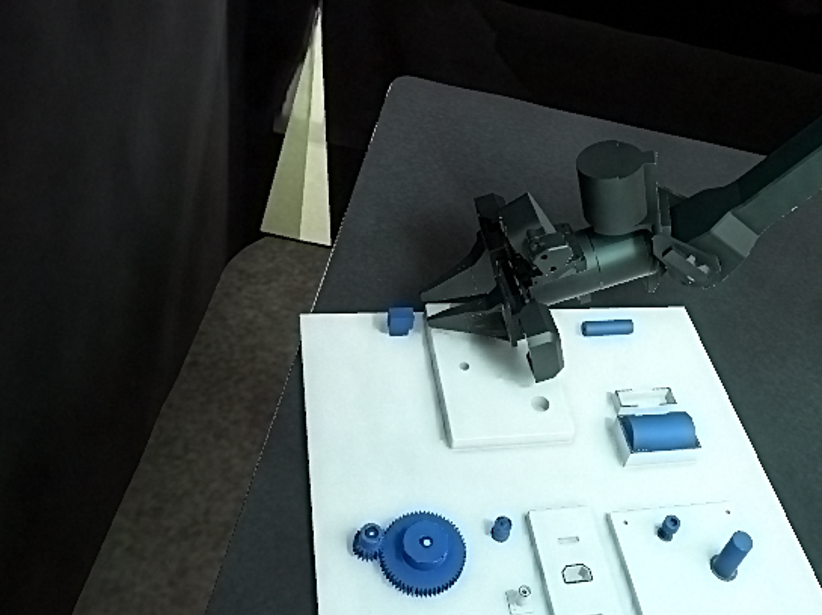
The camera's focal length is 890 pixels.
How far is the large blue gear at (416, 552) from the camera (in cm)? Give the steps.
True span: about 6.1 cm
Opposite edges: (381, 547), (465, 561)
Span in the image = sqrt((465 - 381)^2 + (561 - 547)^2) = 85 px
Depth = focal length * true span / span in the image = 890 * 6.1 / 85 = 63.9 cm
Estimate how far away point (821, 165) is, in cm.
71.0
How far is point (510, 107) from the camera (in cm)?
113.5
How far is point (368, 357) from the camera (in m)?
0.770
